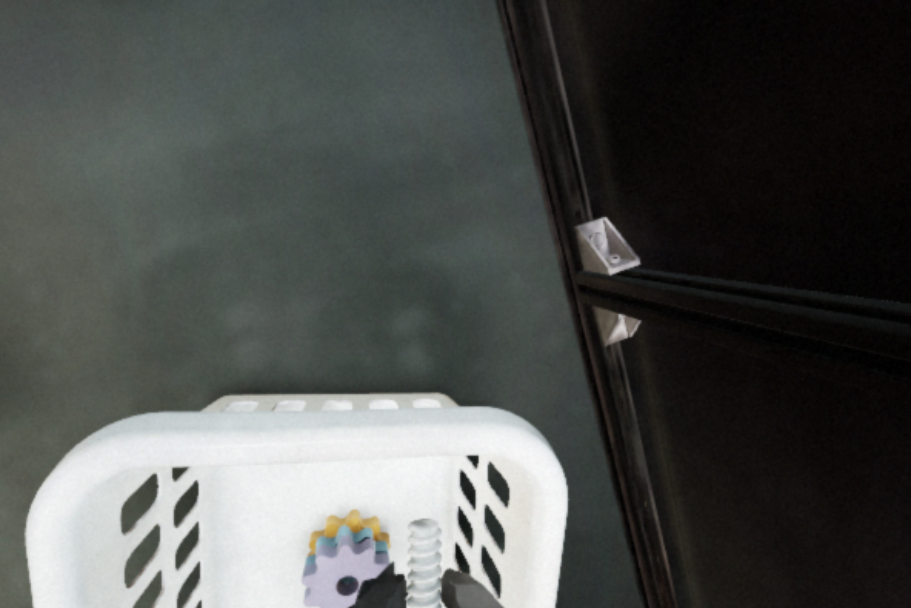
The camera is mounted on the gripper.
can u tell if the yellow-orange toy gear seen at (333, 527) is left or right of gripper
Left, I think.
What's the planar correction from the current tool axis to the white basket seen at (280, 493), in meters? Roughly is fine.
In the end effector's frame, pointing the fingers straight at the white basket seen at (280, 493) calls for a shift of 0.09 m to the left and 0.03 m down.
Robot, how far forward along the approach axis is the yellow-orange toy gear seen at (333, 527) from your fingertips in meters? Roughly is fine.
0.11 m from the fingertips.
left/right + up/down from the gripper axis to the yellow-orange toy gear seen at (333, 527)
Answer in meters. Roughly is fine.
Aligning the claw with the yellow-orange toy gear seen at (333, 527) in gripper coordinates takes 0.06 m to the left and 0.05 m down.
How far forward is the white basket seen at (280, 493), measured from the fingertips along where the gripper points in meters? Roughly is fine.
Something like 0.12 m.
